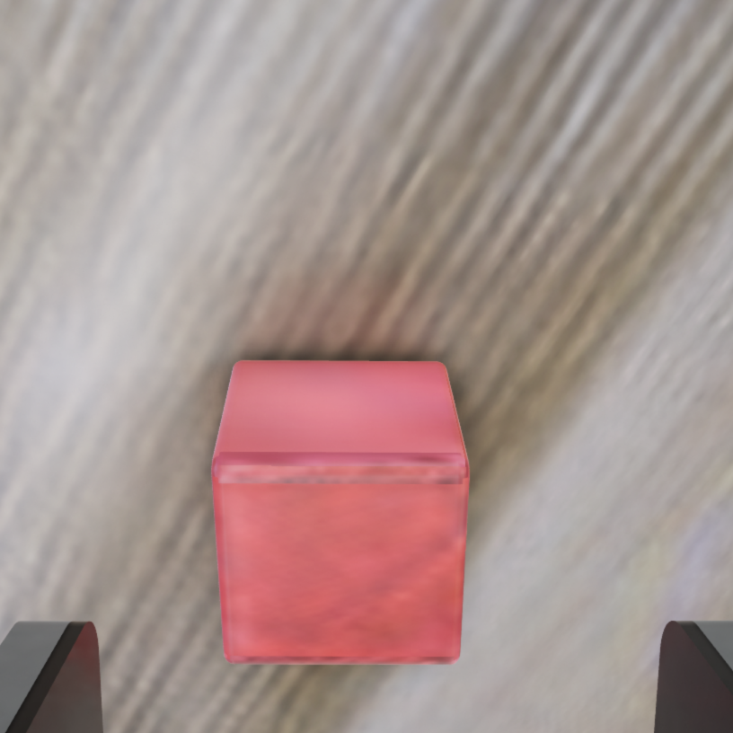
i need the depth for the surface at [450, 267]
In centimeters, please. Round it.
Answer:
14
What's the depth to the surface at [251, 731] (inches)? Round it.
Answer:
7
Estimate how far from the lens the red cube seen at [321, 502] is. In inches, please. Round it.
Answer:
5
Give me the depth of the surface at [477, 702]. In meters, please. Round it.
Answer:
0.17
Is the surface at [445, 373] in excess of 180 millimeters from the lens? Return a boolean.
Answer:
false
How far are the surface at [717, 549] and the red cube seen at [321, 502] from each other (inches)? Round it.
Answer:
3
